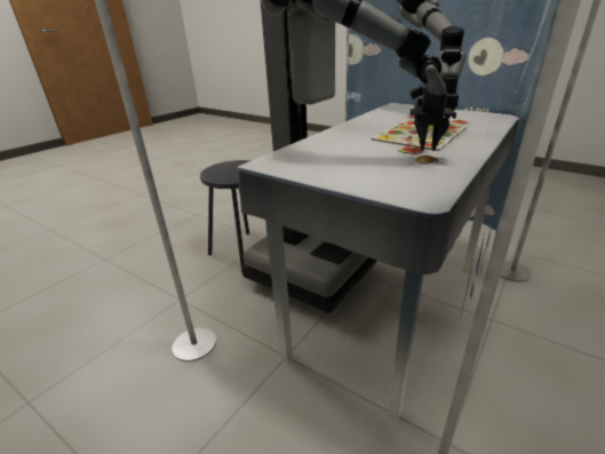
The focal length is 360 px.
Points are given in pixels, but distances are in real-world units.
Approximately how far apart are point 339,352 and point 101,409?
0.803m

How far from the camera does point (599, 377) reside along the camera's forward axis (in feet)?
3.830

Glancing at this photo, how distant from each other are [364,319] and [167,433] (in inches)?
31.36

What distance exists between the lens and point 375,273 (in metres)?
1.742

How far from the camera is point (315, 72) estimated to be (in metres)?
1.225

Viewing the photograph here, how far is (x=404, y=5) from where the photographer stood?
4.078ft

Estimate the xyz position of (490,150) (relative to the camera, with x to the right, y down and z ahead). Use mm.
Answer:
(544, -220, 1016)

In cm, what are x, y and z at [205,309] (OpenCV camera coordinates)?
(-41.5, 35.9, 158.4)

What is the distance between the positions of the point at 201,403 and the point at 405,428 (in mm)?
651

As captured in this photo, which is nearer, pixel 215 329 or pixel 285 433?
pixel 285 433

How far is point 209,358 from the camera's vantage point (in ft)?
4.418

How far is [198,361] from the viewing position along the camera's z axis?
1.336 m

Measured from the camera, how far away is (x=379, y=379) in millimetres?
1222

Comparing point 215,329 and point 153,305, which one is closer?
point 215,329

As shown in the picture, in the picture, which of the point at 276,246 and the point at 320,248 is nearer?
the point at 276,246

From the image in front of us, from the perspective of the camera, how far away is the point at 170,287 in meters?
1.730

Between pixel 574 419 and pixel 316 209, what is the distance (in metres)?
1.043

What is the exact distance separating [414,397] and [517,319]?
2.004 ft

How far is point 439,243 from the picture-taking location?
28.83 inches

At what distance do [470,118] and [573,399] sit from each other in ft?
3.391

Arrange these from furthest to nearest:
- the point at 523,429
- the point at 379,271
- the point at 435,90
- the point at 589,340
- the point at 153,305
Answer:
the point at 379,271, the point at 153,305, the point at 589,340, the point at 523,429, the point at 435,90

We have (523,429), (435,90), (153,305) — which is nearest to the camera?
(435,90)

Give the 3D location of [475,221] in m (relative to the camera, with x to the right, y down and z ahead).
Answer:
(0.777, -0.023, 1.573)
